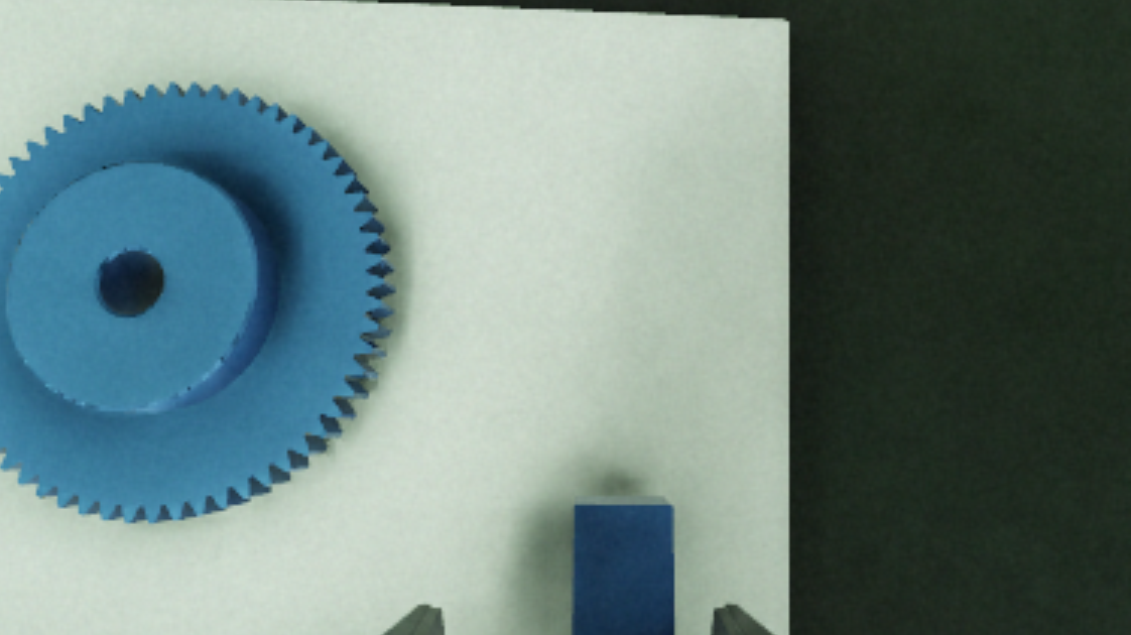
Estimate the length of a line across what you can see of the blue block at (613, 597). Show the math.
Physical span ≈ 1.2 cm
Endpoints: (571, 597), (673, 597)
Span in the image = 673 − 571 = 102 px
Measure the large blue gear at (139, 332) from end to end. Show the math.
Physical span ≈ 6.2 cm
Endpoints: (3, 469), (329, 143)
Span in the image = √((329 − 3)² + (469 − 143)²) = 461 px
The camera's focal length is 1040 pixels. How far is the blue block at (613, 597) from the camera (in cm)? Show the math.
Depth = focal length × physical span ÷ span in the image = 1040 × 1.2 ÷ 102 = 12.2 cm
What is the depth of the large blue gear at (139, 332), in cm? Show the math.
Depth = focal length × physical span ÷ span in the image = 1040 × 6.2 ÷ 461 = 14.0 cm
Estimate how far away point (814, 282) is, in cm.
16.3
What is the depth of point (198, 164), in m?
0.151
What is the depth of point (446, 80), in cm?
16.4
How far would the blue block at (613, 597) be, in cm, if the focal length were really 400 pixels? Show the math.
Depth = focal length × physical span ÷ span in the image = 400 × 1.2 ÷ 102 = 4.7 cm
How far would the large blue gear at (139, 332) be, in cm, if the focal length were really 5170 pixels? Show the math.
Depth = focal length × physical span ÷ span in the image = 5170 × 6.2 ÷ 461 = 69.5 cm
